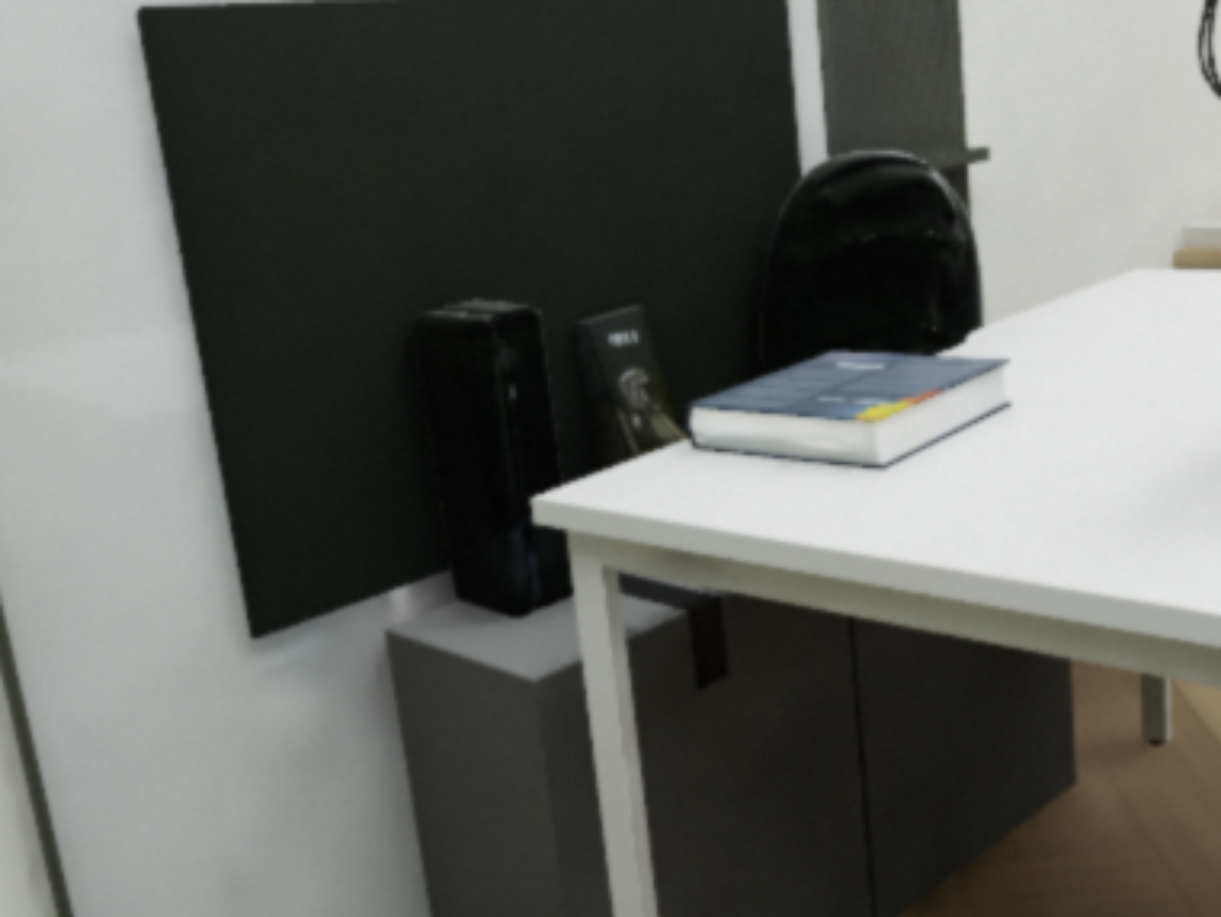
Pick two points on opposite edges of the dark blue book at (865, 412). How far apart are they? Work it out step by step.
Actual span: about 28.8 cm
Edges: (686, 412), (995, 412)
Span in pixels = 995 - 686 = 309 px
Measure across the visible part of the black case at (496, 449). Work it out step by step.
Actual span: about 33.2 cm
Edges: (473, 302), (523, 614)
Span in pixels = sqrt((523 - 473)^2 + (614 - 302)^2) = 316 px
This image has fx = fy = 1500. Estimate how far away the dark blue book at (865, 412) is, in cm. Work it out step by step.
Depth = focal length * actual span / span in pixels = 1500 * 28.8 / 309 = 139.8 cm
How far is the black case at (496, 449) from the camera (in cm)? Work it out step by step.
Depth = focal length * actual span / span in pixels = 1500 * 33.2 / 316 = 157.6 cm
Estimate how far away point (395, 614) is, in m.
1.617
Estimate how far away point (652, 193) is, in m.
1.813
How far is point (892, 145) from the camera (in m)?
2.142
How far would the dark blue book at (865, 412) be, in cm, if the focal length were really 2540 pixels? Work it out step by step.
Depth = focal length * actual span / span in pixels = 2540 * 28.8 / 309 = 236.7 cm
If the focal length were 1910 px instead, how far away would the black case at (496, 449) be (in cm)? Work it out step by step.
Depth = focal length * actual span / span in pixels = 1910 * 33.2 / 316 = 200.7 cm
